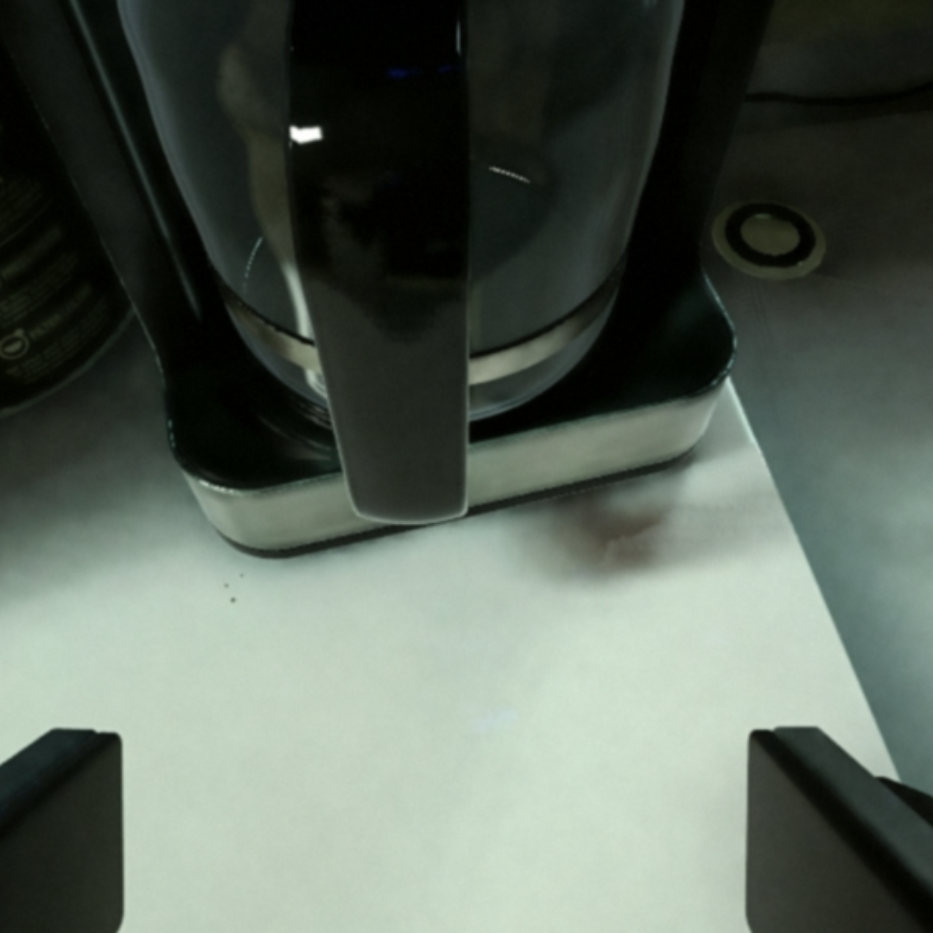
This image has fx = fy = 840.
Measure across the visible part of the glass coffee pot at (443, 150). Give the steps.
Real size: about 12.4 cm
Edges: (180, 193), (641, 193)
Size in pixels = 641 - 180 = 461 px
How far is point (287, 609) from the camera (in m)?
0.30
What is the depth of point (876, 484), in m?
0.49
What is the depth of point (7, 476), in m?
0.33
